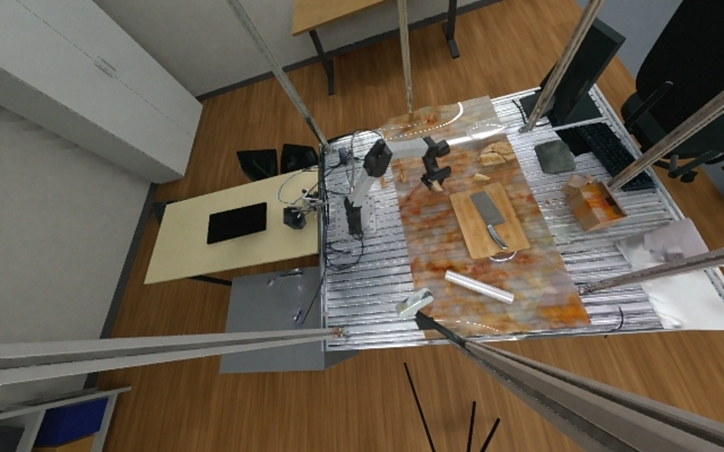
Let me know whether the flat black rectangle near (222, 231) is farther from the camera than 80 cm.
A. No
B. Yes
-> B
What's the additional depth of the keyboard near (594, 139) compared with the cardboard box near (593, 203)?
A. 17 cm
B. 8 cm
-> A
Estimate depth: the spot at pixel (380, 320).
A. 409 cm
B. 106 cm
C. 208 cm
D. 54 cm
-> B
I need the actual distance from the wooden cutting board near (518, 241) to the cardboard box near (593, 203), not the on-screen one.
A. 28 cm
B. 61 cm
-> A
Need depth of the wooden cutting board near (518, 241) from the camera.
A. 54 cm
B. 101 cm
C. 29 cm
-> B
Could you work out the distance between the flat black rectangle near (222, 231) and the kitchen knife near (481, 205)?
A. 149 cm
B. 87 cm
C. 437 cm
D. 255 cm
-> A
